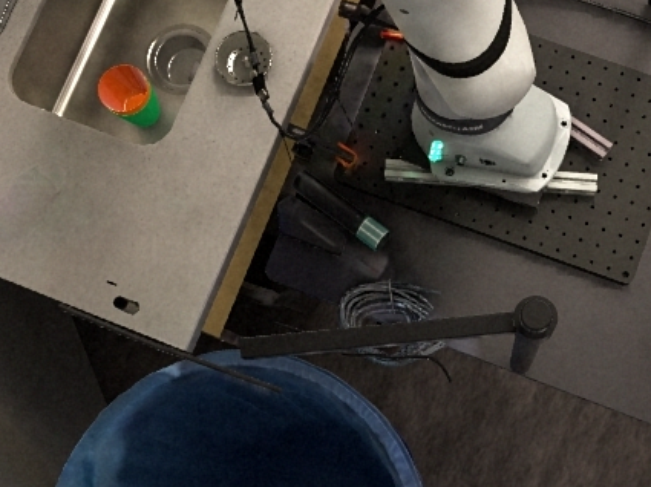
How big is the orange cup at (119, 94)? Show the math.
Physical size ≈ 7.9 cm
Endpoints: (107, 107), (142, 72)
Apparent size = √((142 - 107)² + (107 - 72)²) = 49 px
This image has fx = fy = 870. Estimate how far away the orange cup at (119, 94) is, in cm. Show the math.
Distance from the camera = focal length · physical size / apparent size = 870 · 7.9 / 49 = 140.3 cm
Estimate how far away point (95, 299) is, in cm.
125.3
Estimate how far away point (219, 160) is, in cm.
127.3
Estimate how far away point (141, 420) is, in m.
1.305
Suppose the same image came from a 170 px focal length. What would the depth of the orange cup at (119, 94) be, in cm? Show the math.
Distance from the camera = focal length · physical size / apparent size = 170 · 7.9 / 49 = 27.4 cm
